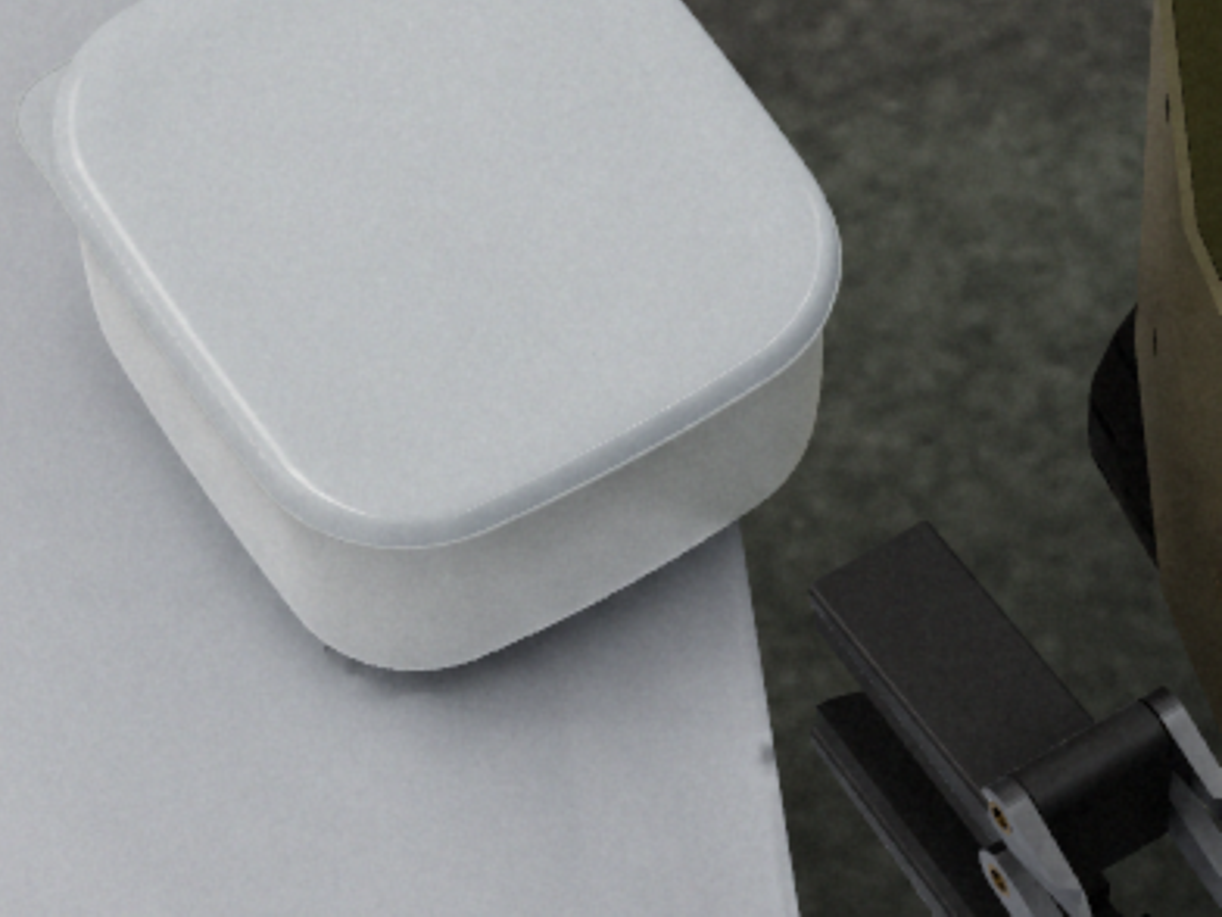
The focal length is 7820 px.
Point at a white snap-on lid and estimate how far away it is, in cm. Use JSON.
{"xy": [413, 104], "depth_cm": 138.2}
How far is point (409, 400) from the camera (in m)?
1.348
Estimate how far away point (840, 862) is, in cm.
207.3
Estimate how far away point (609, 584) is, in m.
1.384
